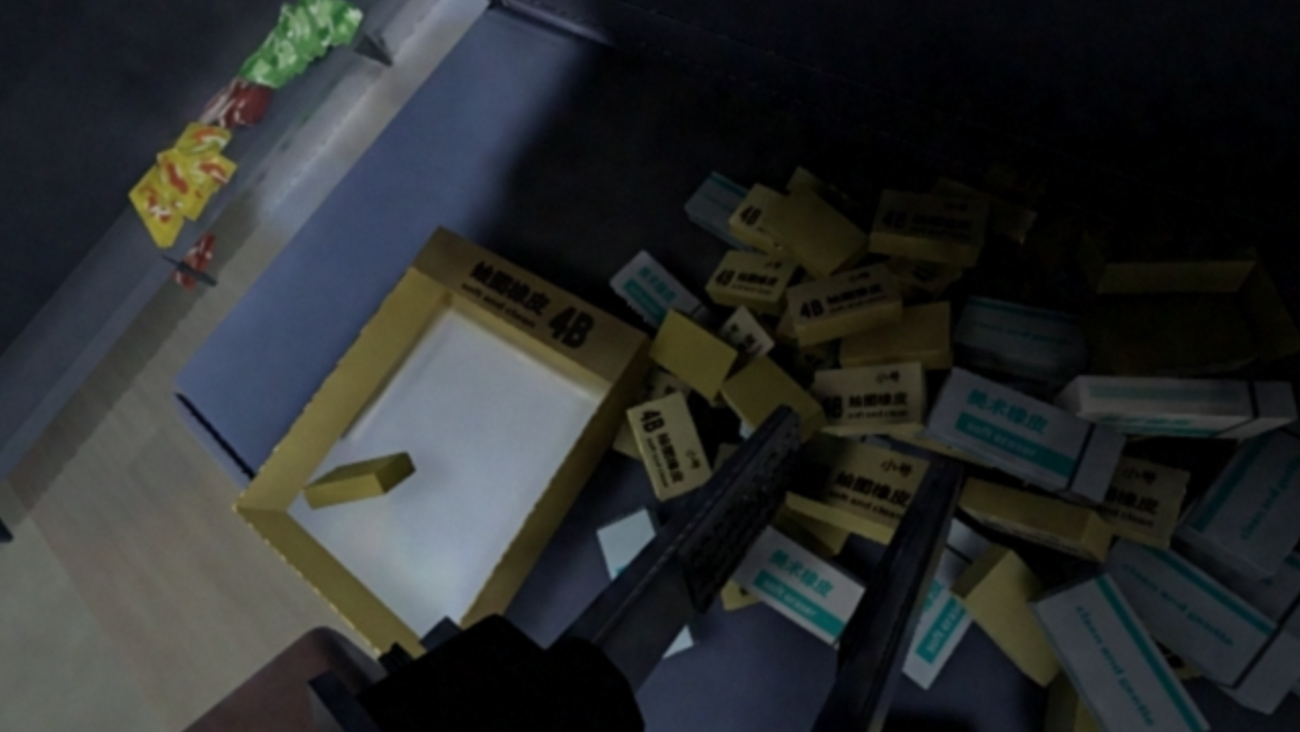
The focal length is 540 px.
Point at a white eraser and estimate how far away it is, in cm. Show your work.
Position in the image: (1160, 588)
Edge pixels: (1169, 649), (1219, 583)
Size in the image = √((1219 − 1169)² + (649 − 583)²) = 83 px
Physical size ≈ 2.4 cm
Distance = focal length × physical size ÷ size in the image = 540 × 2.4 ÷ 83 = 15.6 cm
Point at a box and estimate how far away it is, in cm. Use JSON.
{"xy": [1160, 331], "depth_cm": 15.7}
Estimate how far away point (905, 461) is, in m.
0.14
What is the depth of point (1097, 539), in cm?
15.5
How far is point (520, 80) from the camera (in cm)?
31.1
